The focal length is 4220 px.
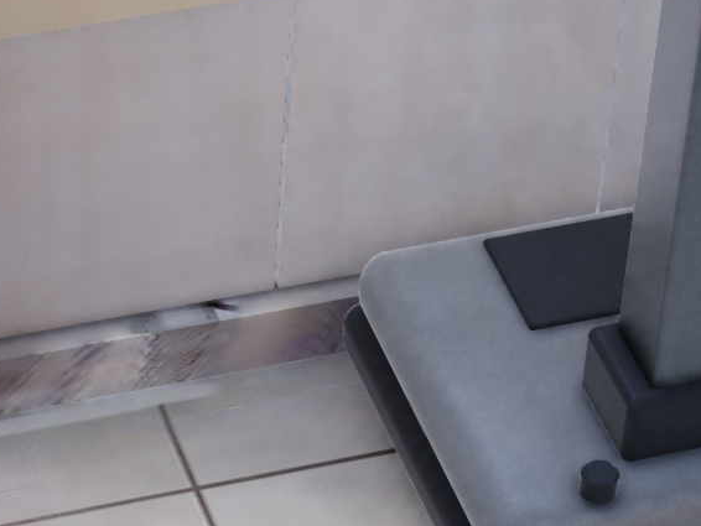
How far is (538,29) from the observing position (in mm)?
4590

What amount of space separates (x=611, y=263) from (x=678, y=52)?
21.35 inches

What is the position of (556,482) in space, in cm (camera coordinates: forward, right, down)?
(433.7, 21.2, 22.5)

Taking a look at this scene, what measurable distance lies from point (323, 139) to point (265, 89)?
0.109m

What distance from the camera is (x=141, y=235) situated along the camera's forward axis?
15.089 ft

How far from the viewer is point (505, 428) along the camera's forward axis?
439.3 centimetres

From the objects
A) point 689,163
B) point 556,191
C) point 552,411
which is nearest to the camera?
point 689,163

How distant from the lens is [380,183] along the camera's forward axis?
4.665 metres

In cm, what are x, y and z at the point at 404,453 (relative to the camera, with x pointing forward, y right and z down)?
(452.5, 5.8, 20.4)

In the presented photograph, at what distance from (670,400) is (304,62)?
551 millimetres

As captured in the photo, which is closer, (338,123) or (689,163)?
(689,163)

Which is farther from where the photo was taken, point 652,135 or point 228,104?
point 228,104

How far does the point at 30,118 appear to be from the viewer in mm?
4439

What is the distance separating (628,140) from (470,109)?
0.702 ft

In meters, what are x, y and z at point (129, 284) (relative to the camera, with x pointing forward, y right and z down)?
(4.640, -0.243, 0.023)

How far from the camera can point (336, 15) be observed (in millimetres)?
4484

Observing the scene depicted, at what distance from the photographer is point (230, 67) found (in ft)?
14.709

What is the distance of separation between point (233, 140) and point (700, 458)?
0.618m

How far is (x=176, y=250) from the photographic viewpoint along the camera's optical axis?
15.191 ft

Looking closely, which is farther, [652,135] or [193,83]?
[193,83]

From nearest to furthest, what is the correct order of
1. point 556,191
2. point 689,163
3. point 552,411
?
point 689,163 → point 552,411 → point 556,191

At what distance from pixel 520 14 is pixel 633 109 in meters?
0.221

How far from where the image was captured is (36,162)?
14.704 feet
